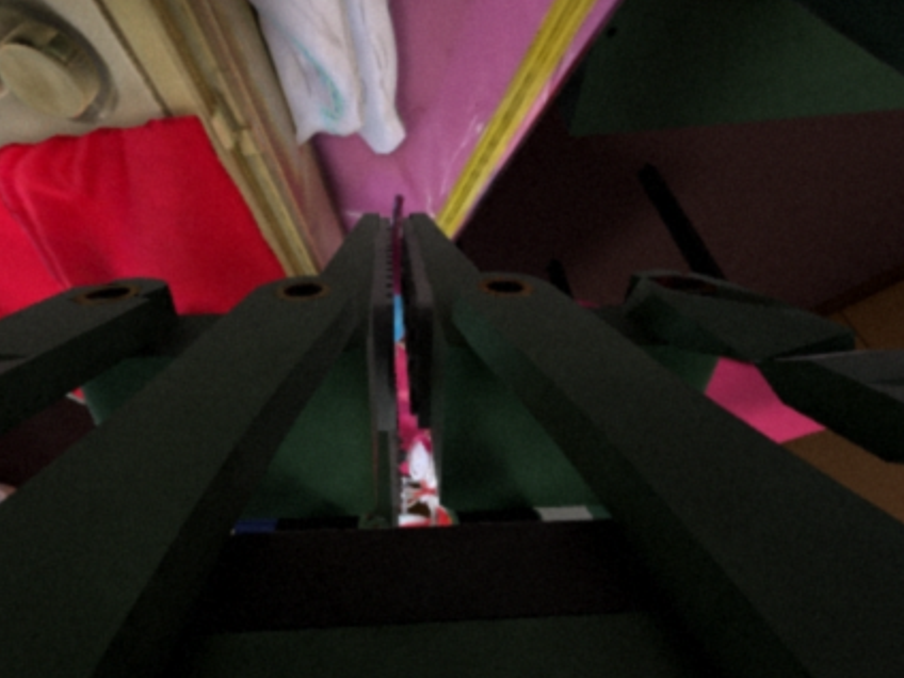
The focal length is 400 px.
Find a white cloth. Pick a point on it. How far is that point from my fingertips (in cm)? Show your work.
Where the fingertips would meet: pixel (395, 254), depth ≈ 11.6 cm
White cloth: pixel (303, 26), depth ≈ 16.9 cm
Forward = object depth - fingertip depth = 16.9 - 11.6 = 5.3 cm
Right of the fingertips ≈ -4.0 cm
Down from the fingertips ≈ -10.9 cm
Total distance = √(forward² + right² + down²) = √(5.3² + (-4.0)² + (-10.9)²) = 12.8 cm
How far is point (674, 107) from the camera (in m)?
0.65
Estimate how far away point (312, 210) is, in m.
0.24
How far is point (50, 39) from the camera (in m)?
0.12
